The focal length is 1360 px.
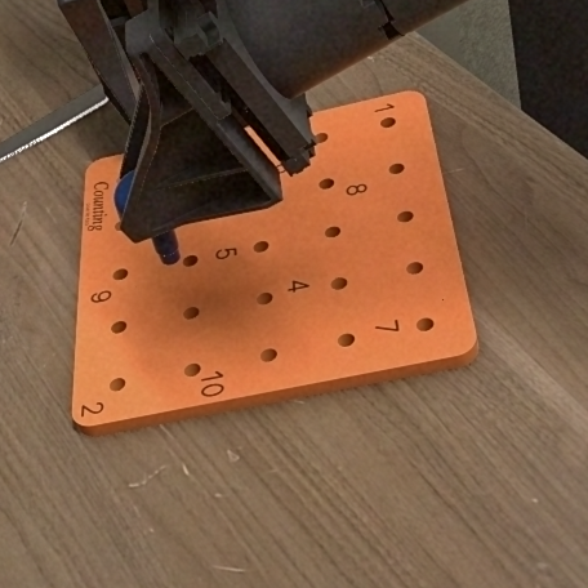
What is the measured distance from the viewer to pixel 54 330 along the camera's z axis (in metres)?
0.739

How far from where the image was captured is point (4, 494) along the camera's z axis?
26.23 inches

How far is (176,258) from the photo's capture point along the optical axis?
0.651m

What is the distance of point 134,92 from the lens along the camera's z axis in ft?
2.543

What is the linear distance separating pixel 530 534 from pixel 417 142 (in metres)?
0.260

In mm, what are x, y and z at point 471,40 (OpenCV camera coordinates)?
(229, -328, 1775)

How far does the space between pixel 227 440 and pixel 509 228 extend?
0.189 meters

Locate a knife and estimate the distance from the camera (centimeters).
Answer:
[75,112], 86.7 centimeters

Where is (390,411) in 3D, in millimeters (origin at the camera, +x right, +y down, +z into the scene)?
(46, 56, 651)

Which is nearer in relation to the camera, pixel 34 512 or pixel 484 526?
pixel 484 526

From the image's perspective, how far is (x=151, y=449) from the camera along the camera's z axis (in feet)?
2.185

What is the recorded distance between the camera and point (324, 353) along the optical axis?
2.203ft

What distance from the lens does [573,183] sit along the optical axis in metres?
0.730

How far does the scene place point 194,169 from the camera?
585 mm

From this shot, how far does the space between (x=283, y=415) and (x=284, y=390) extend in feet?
0.042

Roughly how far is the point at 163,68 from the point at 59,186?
312 millimetres

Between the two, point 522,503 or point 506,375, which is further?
point 506,375

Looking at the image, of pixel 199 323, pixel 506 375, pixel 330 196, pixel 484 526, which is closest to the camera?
pixel 484 526
